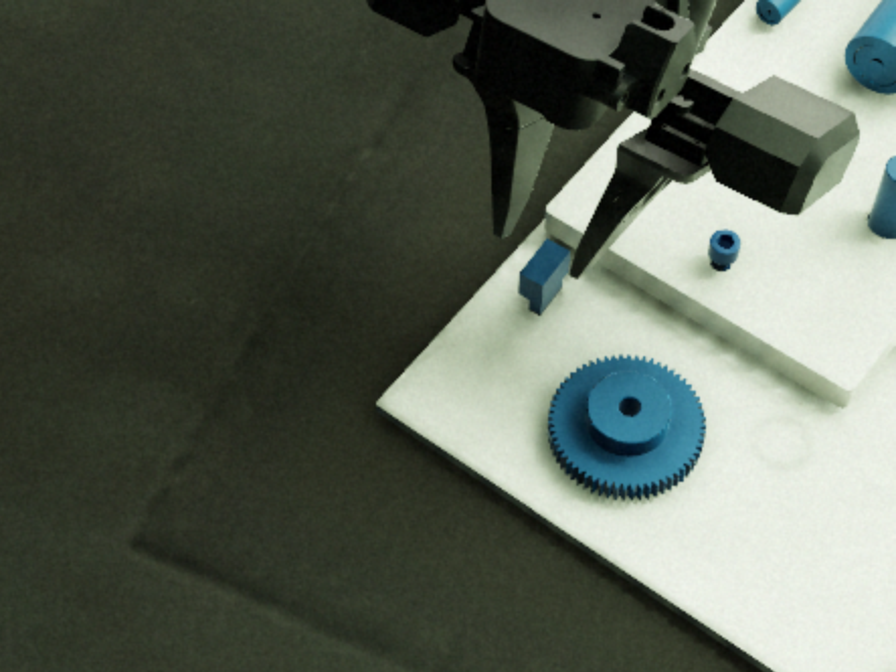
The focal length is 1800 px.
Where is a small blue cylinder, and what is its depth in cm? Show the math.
Pixel: (723, 249)
Edges: (718, 271), (728, 230)
Apparent size = √((728 − 718)² + (271 − 230)²) = 42 px
Real size ≈ 1.8 cm
Distance = focal length × real size / apparent size = 1800 × 1.8 / 42 = 77.1 cm
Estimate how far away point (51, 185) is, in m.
0.807
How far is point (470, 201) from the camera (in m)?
0.793
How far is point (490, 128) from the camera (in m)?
0.699
